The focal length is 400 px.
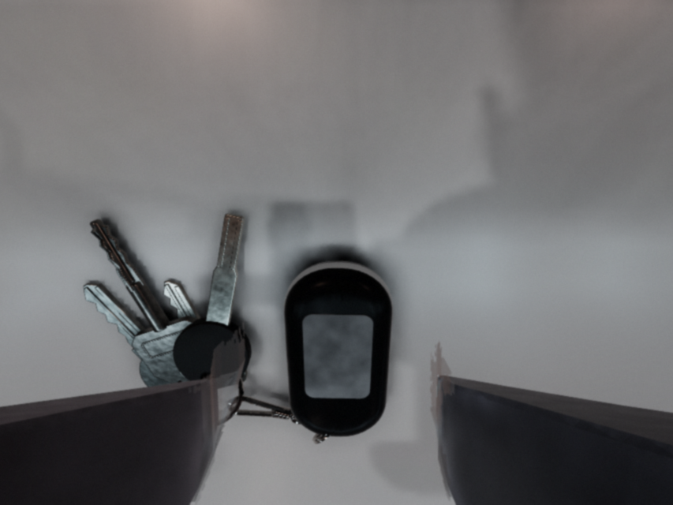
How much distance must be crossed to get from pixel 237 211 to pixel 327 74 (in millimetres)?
50

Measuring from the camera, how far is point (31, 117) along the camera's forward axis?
12.1cm

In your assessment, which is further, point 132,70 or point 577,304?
point 577,304

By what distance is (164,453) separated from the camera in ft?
0.211

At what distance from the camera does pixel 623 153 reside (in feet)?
0.383

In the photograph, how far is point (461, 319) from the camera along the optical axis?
144mm

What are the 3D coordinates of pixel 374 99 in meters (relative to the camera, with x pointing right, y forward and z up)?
(0.011, 0.114, 0.043)

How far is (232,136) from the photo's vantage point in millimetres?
120

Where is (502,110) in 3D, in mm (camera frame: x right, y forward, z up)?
(48, 113, 41)

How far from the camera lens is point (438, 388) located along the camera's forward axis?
8.8cm

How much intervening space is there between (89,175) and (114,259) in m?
0.027

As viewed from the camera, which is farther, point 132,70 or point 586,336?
point 586,336

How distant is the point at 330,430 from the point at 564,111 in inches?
5.21

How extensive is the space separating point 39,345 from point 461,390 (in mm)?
159

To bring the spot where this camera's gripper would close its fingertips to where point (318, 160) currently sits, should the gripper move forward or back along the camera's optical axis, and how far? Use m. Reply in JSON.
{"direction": "forward", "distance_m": 0.032}

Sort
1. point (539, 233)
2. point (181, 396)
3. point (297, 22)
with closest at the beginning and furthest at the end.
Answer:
point (181, 396), point (297, 22), point (539, 233)

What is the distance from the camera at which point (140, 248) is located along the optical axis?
137 millimetres

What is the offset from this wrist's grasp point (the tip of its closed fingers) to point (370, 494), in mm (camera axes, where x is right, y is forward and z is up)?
(17, 96, -80)

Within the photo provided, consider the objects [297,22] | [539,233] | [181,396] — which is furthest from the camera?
[539,233]

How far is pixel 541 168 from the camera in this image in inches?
4.72

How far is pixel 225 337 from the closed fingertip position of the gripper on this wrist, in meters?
0.062

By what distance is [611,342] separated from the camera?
145 millimetres

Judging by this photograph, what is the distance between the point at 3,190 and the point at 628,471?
16.5 cm

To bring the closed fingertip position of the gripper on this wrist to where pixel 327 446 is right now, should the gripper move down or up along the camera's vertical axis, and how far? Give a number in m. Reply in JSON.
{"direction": "down", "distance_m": 0.052}

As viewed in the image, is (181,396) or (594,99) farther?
(594,99)

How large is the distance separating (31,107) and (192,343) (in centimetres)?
8.5

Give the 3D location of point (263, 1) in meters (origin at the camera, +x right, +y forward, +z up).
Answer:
(-0.019, 0.105, 0.065)
